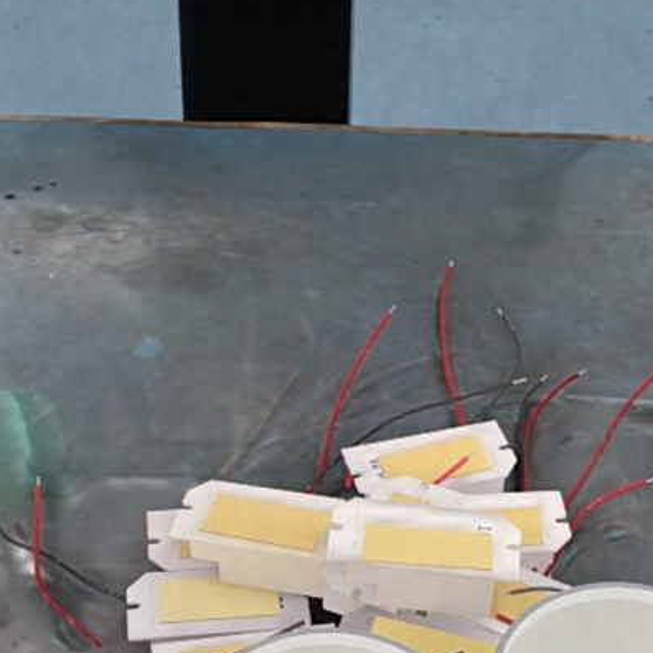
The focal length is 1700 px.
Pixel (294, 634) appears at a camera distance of 63.8 centimeters.
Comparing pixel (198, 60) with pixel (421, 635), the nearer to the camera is pixel (421, 635).
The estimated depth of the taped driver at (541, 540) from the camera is 86.8 centimeters.
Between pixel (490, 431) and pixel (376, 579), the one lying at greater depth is pixel (490, 431).
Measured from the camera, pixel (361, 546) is 78.5 centimeters away.
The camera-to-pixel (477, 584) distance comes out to 77.8 centimeters.
